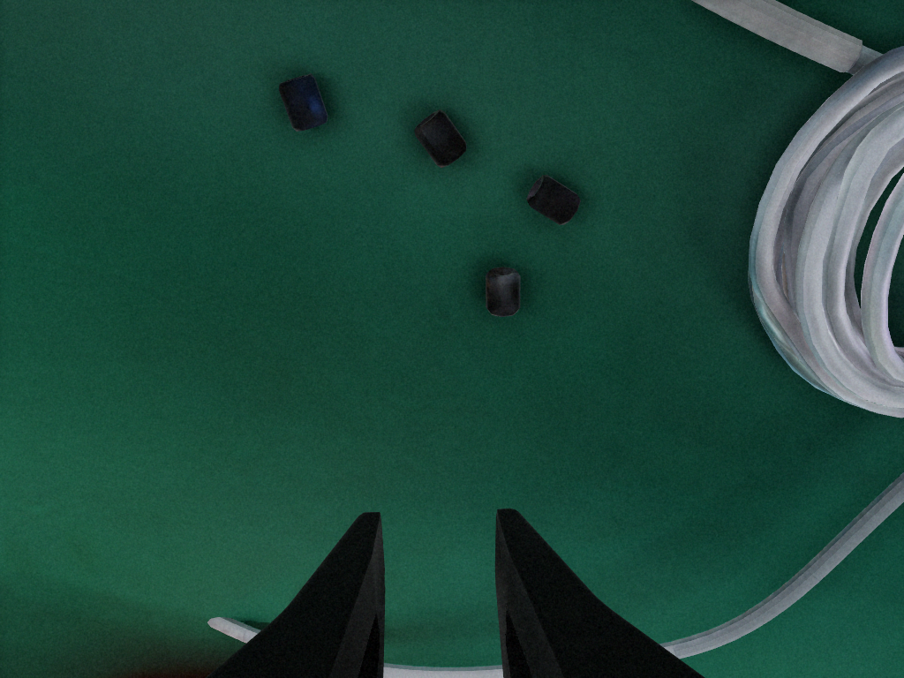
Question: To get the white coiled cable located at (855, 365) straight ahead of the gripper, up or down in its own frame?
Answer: up

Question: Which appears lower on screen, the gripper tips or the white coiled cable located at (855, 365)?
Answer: the gripper tips

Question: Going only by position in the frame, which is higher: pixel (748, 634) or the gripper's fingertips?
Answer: the gripper's fingertips

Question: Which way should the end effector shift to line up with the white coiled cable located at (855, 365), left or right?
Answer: right

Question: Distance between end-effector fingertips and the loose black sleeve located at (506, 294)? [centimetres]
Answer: approximately 5.9 cm

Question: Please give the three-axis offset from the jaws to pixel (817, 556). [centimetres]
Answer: right by 8.8 cm, down by 4.1 cm, forward by 3.8 cm

